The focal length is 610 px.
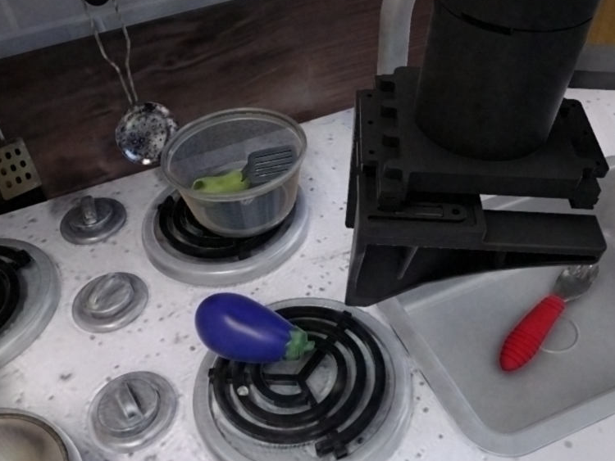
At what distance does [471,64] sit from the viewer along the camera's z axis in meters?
0.22

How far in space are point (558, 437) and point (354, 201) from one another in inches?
6.84

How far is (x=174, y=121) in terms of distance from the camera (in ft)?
1.55

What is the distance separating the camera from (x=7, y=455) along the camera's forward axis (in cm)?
33.0

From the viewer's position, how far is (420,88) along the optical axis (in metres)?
0.25

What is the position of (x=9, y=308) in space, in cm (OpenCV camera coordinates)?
(-20.8, 5.4, 42.7)

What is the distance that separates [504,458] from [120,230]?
13.15 inches

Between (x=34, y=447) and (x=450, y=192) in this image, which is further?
(x=34, y=447)

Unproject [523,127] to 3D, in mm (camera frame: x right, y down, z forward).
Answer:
(81, -39, 231)

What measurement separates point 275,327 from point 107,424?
0.12 m

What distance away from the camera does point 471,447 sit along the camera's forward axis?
1.131 feet

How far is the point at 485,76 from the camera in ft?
0.71

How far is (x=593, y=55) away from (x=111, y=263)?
14.43 inches

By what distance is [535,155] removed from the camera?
0.24m

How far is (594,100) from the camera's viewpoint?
0.58 metres

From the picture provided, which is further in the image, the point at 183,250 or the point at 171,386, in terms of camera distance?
the point at 183,250

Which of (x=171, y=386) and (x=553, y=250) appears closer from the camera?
(x=553, y=250)
